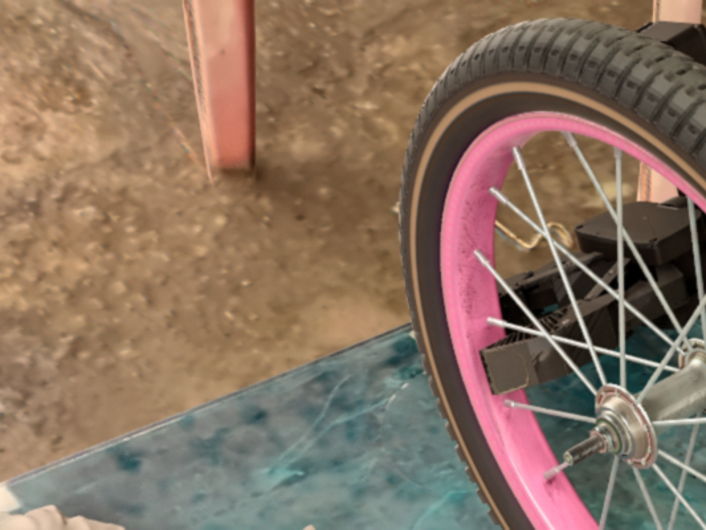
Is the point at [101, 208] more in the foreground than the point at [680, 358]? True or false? false
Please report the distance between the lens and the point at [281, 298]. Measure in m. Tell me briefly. About 2.96 meters from the camera.
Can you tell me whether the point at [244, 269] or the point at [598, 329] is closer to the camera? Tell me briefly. The point at [598, 329], it seems.
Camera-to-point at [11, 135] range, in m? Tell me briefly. 3.20 meters.
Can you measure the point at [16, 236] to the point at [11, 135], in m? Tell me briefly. That's roughly 0.21 meters.
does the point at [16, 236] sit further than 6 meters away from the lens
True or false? false
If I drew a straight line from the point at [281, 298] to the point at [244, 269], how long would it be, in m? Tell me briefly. That's roughly 0.07 meters.
